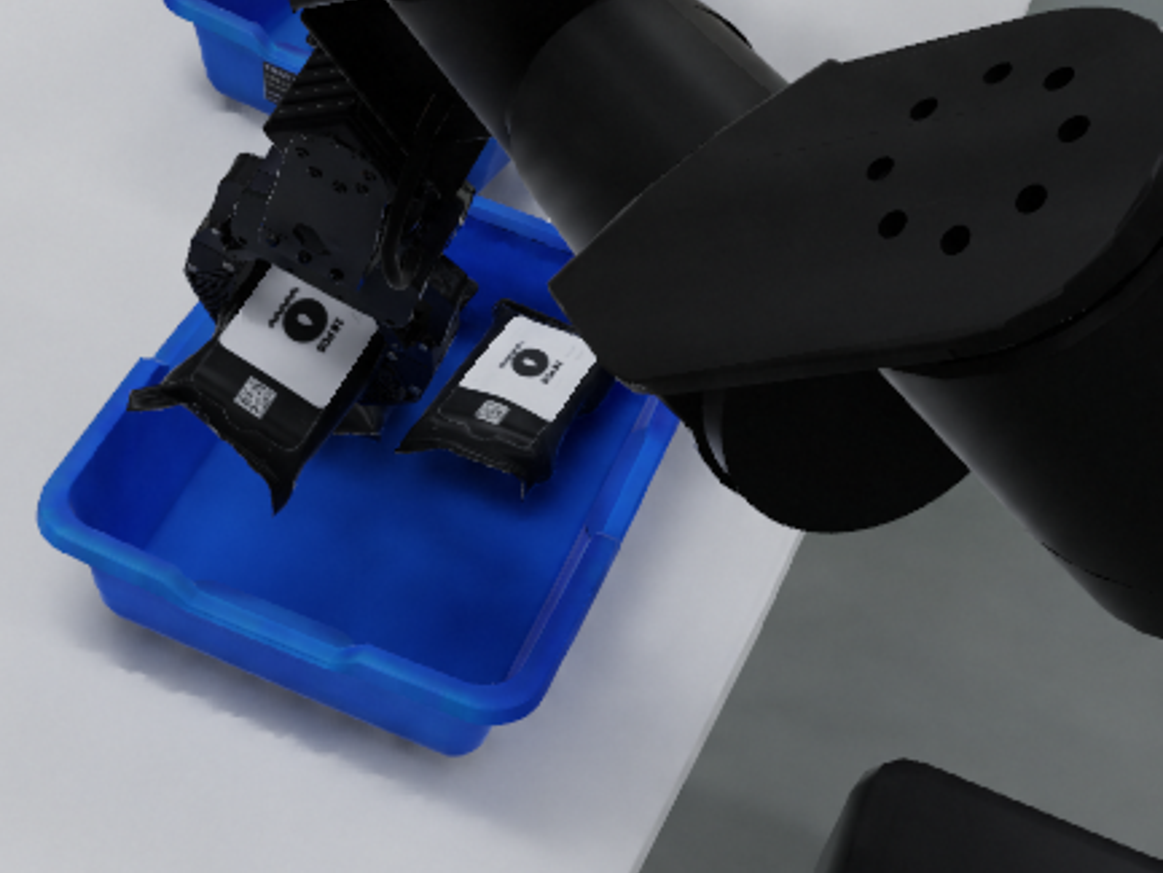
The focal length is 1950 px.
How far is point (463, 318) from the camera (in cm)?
107.9
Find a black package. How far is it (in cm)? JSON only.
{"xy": [525, 380], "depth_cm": 99.7}
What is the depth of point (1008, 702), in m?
1.92
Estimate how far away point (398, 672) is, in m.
0.81
